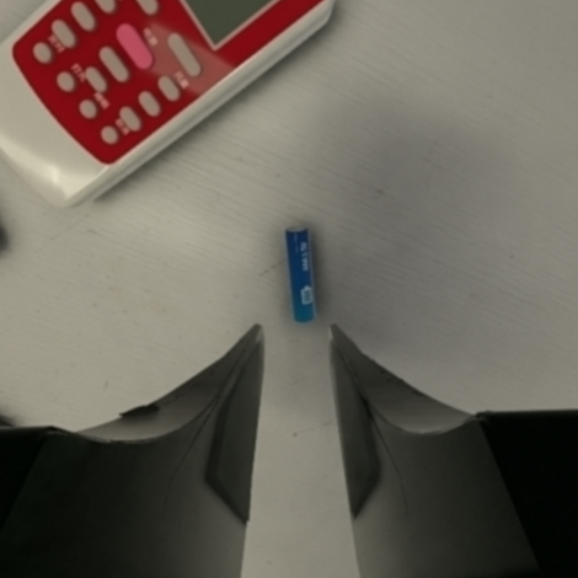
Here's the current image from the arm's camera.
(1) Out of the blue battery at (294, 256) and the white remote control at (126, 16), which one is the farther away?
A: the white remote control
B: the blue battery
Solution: B
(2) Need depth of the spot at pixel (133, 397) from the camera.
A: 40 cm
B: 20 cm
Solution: B
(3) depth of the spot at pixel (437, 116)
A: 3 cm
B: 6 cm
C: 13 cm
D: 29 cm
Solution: C
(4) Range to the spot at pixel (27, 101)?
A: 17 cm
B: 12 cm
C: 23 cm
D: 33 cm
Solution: B
